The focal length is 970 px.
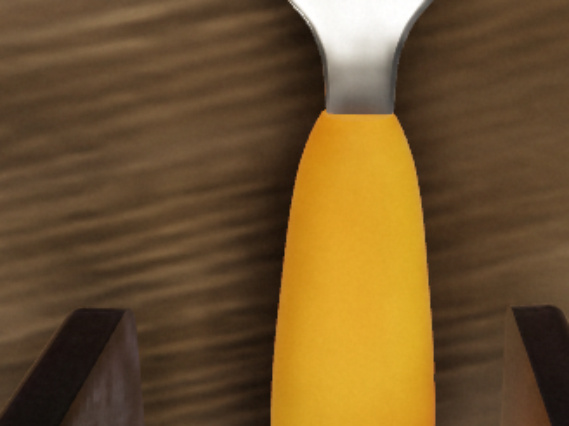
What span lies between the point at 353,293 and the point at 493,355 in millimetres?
32

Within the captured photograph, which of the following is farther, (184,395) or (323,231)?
(184,395)

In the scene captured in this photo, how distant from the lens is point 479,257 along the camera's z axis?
128 mm

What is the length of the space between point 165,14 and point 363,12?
1.07 inches

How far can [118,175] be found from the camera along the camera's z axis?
129 millimetres

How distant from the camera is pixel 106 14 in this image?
122mm

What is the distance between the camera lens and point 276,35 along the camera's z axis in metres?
0.121

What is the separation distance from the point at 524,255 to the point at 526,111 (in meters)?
0.020

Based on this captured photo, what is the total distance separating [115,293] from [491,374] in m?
0.053

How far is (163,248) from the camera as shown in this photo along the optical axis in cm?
13.2

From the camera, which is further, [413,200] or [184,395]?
[184,395]

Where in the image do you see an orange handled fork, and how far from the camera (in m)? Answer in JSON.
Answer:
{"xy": [339, 338], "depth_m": 0.113}

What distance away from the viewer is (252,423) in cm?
13.9

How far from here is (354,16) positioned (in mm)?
108

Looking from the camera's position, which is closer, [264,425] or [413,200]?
[413,200]

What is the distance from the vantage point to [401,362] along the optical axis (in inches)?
4.50

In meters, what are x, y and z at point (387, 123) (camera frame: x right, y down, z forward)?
(0.012, -0.010, 0.108)

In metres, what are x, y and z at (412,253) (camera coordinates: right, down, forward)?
(0.015, 0.005, 0.112)
